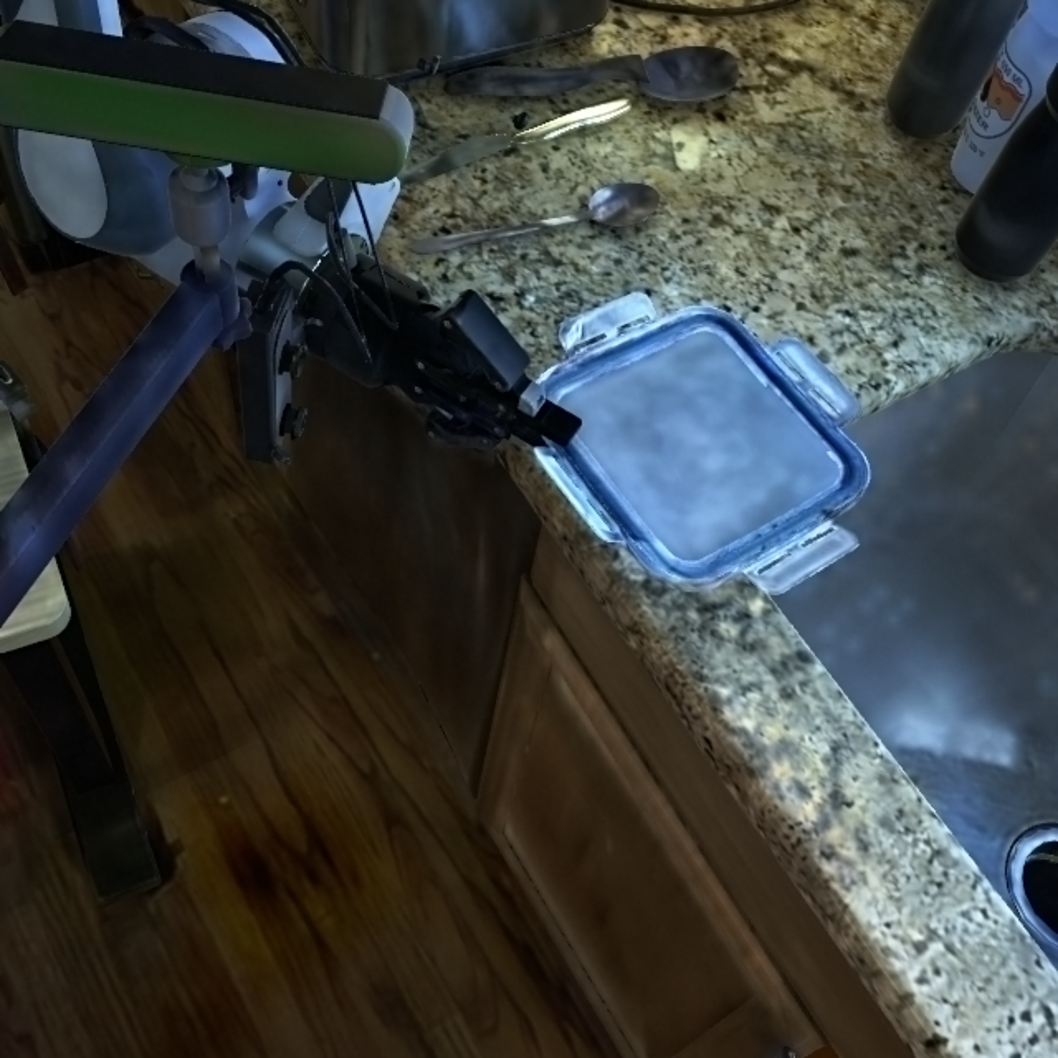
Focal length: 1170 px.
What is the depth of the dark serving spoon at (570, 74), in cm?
101.1
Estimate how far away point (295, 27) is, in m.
1.01
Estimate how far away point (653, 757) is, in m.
0.88
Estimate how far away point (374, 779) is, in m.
1.62
